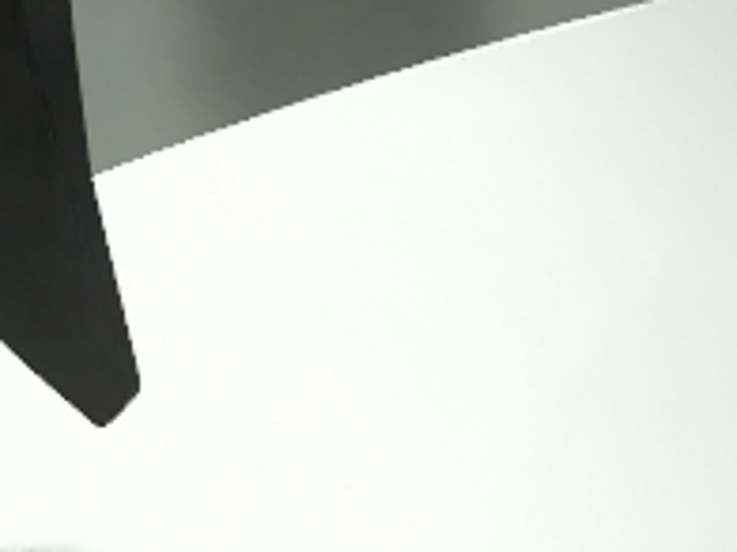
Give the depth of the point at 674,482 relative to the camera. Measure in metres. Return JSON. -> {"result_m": 1.25}
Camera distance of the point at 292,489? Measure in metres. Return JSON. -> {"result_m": 1.27}
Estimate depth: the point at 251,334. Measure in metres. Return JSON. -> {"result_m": 1.31}
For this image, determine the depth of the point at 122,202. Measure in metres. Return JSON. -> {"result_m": 1.35}
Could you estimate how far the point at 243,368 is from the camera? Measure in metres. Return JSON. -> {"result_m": 1.30}
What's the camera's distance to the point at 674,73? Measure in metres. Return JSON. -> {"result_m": 1.35}
